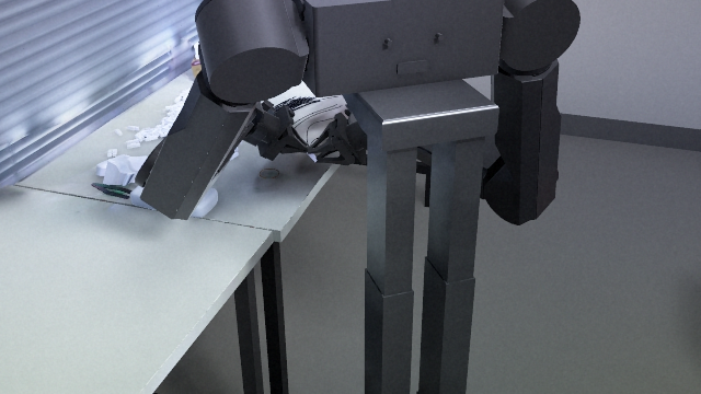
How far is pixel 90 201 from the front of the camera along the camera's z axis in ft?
5.09

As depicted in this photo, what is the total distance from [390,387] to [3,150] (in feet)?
3.45

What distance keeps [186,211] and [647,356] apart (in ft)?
5.08

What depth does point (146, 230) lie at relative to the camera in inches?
57.24

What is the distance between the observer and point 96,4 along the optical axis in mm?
1921

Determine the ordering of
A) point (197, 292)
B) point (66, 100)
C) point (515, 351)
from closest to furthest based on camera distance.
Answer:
point (197, 292) → point (66, 100) → point (515, 351)

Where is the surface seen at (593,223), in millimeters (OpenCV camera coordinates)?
(900, 100, 2895)

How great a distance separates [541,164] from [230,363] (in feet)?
4.19

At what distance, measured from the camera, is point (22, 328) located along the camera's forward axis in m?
1.20

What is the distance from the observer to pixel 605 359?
2.23 m

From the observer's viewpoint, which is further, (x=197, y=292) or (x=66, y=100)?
(x=66, y=100)

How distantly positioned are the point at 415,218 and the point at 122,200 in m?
1.55

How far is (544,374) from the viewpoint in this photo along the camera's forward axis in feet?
7.16

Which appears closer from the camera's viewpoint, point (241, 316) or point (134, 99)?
point (241, 316)

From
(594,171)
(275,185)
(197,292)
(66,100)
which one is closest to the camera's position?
(197,292)

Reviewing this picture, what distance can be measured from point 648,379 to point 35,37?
1803 millimetres

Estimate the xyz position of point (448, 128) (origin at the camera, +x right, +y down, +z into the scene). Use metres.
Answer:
(0.121, -0.084, 0.960)

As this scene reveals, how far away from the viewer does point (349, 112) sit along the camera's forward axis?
1636 millimetres

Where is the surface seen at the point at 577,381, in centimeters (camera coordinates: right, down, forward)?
(62.8, 51.0, 215.7)

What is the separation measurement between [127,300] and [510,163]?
662 millimetres

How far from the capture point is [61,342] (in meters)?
1.17

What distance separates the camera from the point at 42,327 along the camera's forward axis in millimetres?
1203

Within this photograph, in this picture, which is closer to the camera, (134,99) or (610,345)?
(134,99)
